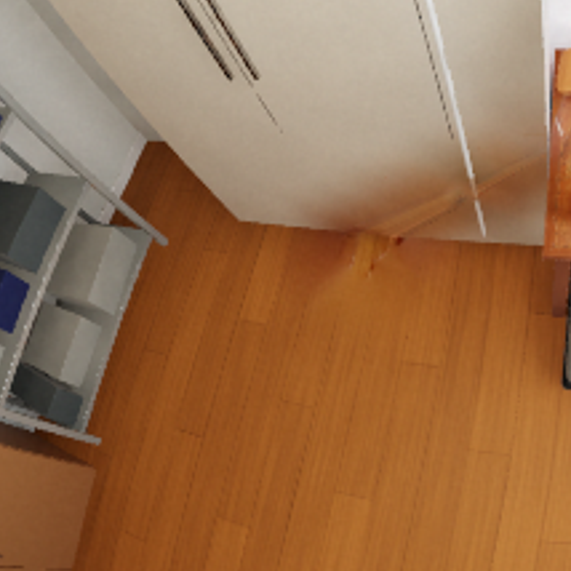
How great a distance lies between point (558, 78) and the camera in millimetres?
1270

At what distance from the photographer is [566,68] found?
125.1 cm

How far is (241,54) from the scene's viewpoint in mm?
1211

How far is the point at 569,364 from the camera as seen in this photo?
4.562 ft
